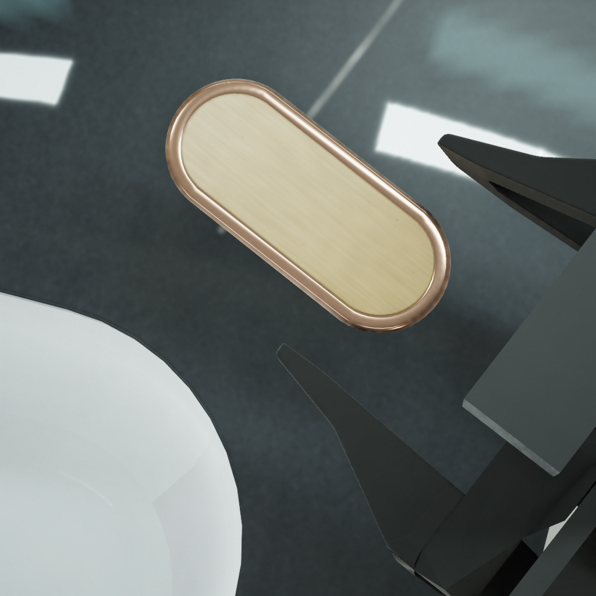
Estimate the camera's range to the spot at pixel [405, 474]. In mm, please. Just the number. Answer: 520
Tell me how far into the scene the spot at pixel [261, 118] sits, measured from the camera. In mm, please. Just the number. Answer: 579
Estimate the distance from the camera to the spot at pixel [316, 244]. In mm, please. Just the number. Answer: 576
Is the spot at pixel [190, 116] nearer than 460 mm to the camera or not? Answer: No.
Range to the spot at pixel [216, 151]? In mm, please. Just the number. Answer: 579
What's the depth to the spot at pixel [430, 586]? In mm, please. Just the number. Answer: 521
